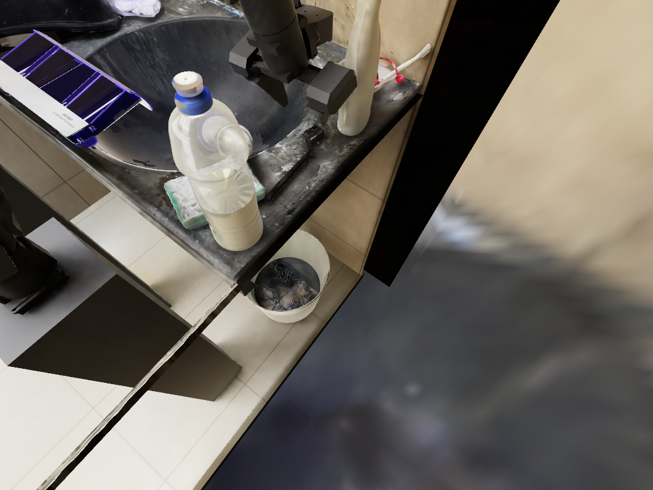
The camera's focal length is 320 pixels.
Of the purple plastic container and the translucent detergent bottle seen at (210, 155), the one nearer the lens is the translucent detergent bottle.
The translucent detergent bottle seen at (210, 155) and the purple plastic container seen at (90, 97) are 41 cm apart.
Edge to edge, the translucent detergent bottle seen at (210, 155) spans 6 cm.
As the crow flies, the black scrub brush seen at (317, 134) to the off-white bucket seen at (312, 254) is 73 cm.
